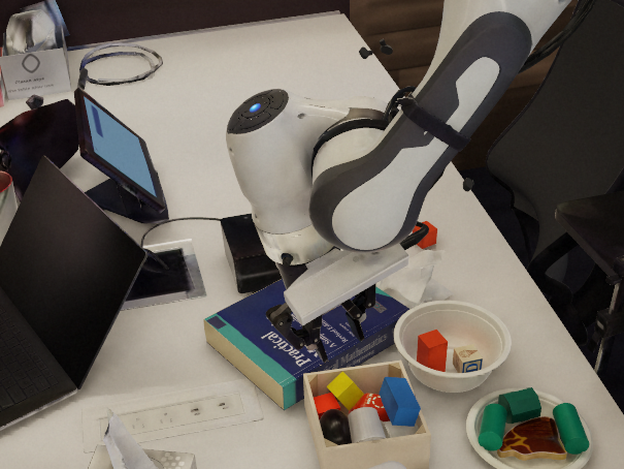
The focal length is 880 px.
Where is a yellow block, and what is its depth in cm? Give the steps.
Pixel: (343, 389)
Edge pixels: (334, 379), (356, 402)
Size in pixels = sqrt((356 - 334)^2 + (402 - 379)^2) = 32 px
True size: about 4.0 cm
Distance from the camera = focal length * true size / size in pixels = 880 * 4.0 / 32 = 110.0 cm
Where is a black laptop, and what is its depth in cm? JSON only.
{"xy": [71, 286], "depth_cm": 128.4}
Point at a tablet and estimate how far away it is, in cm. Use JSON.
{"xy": [128, 157], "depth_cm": 154.5}
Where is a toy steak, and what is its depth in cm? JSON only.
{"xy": [527, 437], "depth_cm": 109.8}
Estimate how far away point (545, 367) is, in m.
1.216
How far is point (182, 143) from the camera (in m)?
1.798
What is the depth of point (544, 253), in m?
1.491
